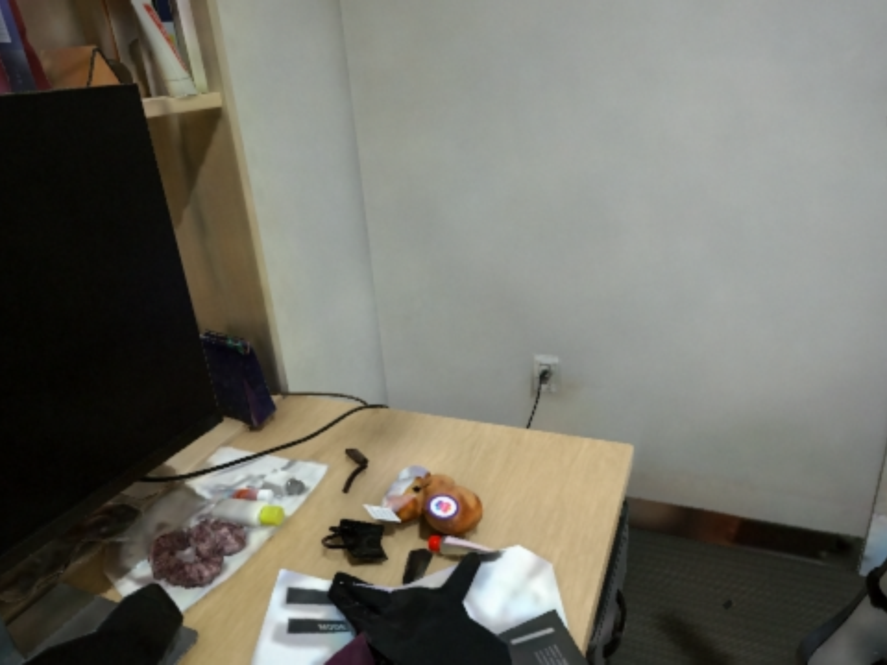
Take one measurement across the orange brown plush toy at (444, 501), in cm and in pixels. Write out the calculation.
Real size ≈ 11.7 cm
Edges: (388, 491), (482, 509)
Apparent size = √((482 - 388)² + (509 - 491)²) = 96 px
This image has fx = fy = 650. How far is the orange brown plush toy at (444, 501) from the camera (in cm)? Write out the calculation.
Distance from the camera = focal length · real size / apparent size = 650 · 11.7 / 96 = 79.2 cm
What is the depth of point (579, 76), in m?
1.43
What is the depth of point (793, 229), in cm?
138.8
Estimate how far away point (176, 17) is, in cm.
85.8
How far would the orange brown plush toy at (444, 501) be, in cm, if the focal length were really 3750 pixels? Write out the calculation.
Distance from the camera = focal length · real size / apparent size = 3750 · 11.7 / 96 = 457.0 cm
